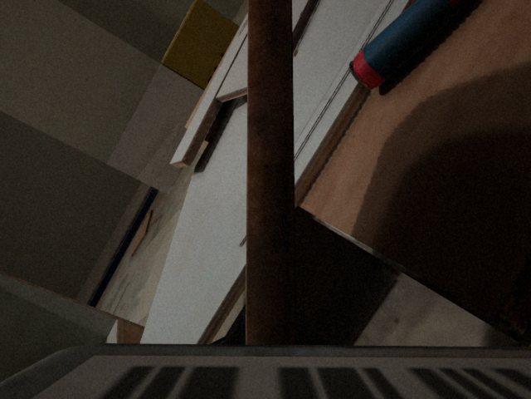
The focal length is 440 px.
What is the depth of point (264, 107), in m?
0.132
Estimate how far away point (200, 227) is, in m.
0.619
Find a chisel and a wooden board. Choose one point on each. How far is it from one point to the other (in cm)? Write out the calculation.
Chisel: pixel (383, 49), depth ≈ 34.1 cm
Wooden board: pixel (276, 301), depth ≈ 12.1 cm
Difference in the image plane ≈ 17.0 cm
Depth difference = 34.1 - 12.1 = 22.0 cm
Distance = √(difference in the image plane² + depth difference²) = √(17.0² + 22.0²) = 27.8 cm
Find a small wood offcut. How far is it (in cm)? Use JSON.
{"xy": [142, 234], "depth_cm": 204.6}
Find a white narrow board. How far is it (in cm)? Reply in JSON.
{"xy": [185, 150], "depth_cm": 78.6}
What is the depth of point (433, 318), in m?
0.388
